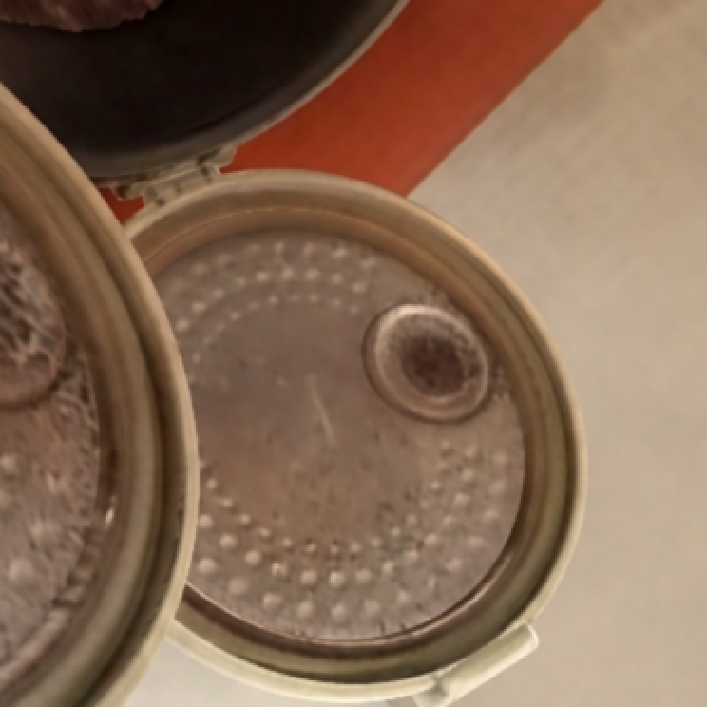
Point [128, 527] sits 14.1in from the camera.
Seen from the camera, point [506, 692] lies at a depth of 30.7in.
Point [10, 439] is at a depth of 13.9in.
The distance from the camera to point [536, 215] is 30.9in.
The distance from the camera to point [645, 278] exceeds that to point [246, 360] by 5.8in.
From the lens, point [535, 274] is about 30.8in away.
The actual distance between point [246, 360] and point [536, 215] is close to 9.9in.
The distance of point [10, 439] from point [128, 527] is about 1.6in.
